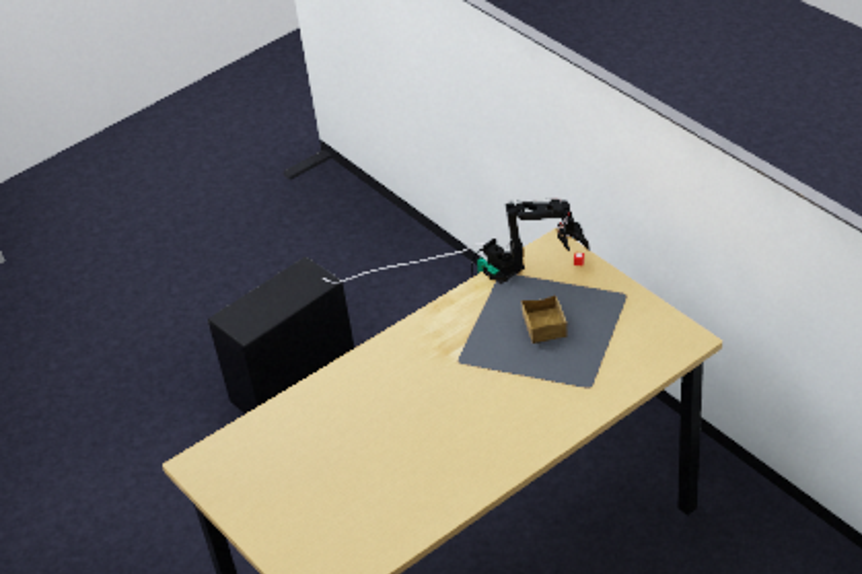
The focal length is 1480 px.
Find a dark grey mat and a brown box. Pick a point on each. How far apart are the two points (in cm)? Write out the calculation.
Dark grey mat: at (507, 350), depth ≈ 416.3 cm
Brown box: at (542, 330), depth ≈ 415.7 cm
Gap across the image ≈ 11.4 cm
Depth gap = 416.3 - 415.7 = 0.6 cm
Straight-line distance = √(gap across the image² + depth gap²) = √(11.4² + 0.6²) = 11.4 cm
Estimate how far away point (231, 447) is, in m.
3.952
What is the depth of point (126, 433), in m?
5.024
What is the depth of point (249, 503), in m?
3.808
